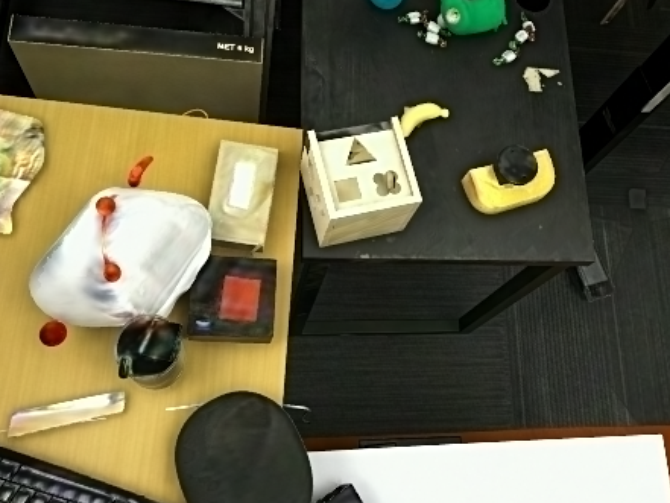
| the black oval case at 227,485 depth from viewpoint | 104 centimeters |
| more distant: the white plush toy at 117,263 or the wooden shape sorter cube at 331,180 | the wooden shape sorter cube |
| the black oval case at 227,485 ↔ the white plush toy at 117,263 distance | 32 centimeters |
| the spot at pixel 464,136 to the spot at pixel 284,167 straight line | 32 centimeters |
